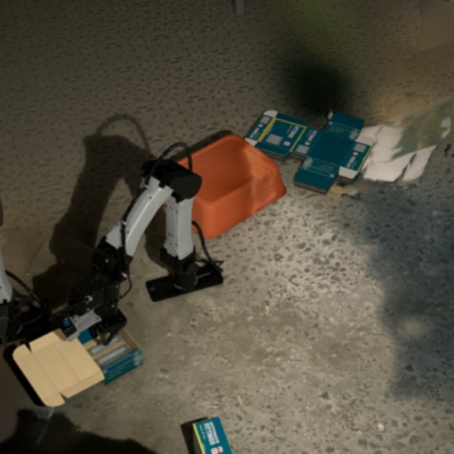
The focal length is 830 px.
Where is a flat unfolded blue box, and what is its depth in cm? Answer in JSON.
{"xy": [325, 149], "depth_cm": 261.4}
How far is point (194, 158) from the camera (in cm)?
244.7
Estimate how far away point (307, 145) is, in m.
2.624
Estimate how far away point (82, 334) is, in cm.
204.8
